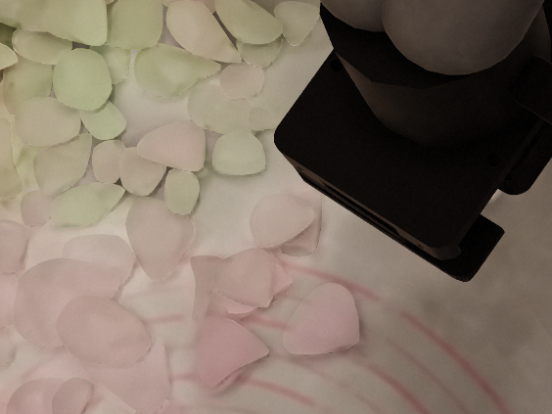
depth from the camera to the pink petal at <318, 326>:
592mm
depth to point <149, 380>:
597mm
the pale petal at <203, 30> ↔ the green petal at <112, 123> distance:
56mm
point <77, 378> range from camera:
602mm
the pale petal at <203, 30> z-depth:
629mm
